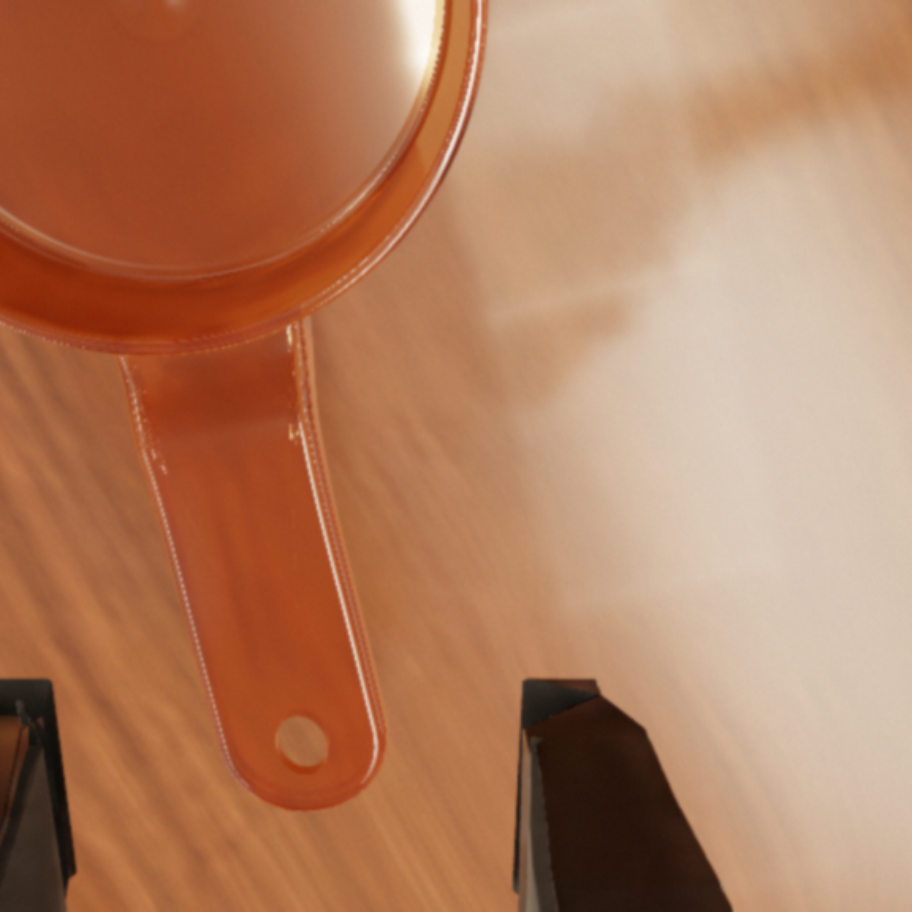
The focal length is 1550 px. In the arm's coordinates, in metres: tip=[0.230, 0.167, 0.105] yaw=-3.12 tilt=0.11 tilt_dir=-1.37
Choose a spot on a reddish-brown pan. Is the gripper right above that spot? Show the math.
Reddish-brown pan: at (146, 225)
Where the gripper would land: (340, 572)
Offset right in the picture ≈ -0.027 m
Offset up in the picture ≈ 0.040 m
Picture right, in the arm's axes = (cos(yaw), sin(yaw)) = (cos(-3.12), sin(-3.12)) = (-1.000, -0.022)
Picture up, in the arm's axes = (-sin(yaw), cos(yaw)) = (0.022, -1.000)
Move = offset right × picture right + offset up × picture up = -0.027 × (-1.000, -0.022) + 0.040 × (0.022, -1.000) = (0.028, -0.039) m
Target = tip + move = (0.230, 0.167) + (0.028, -0.039) = (0.258, 0.128) m
Length of the move = √(0.028² + (-0.039)²) = 0.048 m
Lined up (within 0.02 m)? 0.048 ≥ 0.02, so no
